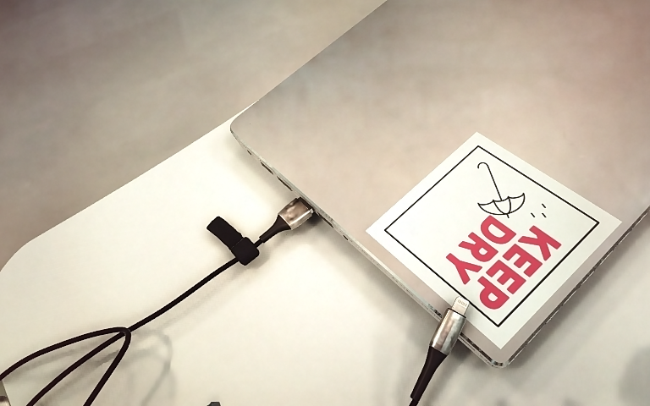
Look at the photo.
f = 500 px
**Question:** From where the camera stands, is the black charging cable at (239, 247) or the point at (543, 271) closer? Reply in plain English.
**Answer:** Depth-wise, of the black charging cable at (239, 247) and the point at (543, 271), the nearer is the point at (543, 271).

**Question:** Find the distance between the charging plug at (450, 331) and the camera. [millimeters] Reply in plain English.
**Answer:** The charging plug at (450, 331) is at a depth of 230 mm.

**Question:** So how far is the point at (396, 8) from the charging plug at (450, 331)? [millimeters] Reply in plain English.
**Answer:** A string stretched from the point at (396, 8) to the charging plug at (450, 331) would measure 245 mm.

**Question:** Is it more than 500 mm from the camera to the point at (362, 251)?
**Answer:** no

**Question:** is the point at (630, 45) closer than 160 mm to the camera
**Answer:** no

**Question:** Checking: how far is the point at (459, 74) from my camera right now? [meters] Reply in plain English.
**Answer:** The point at (459, 74) appears at a camera distance of 0.320 m.

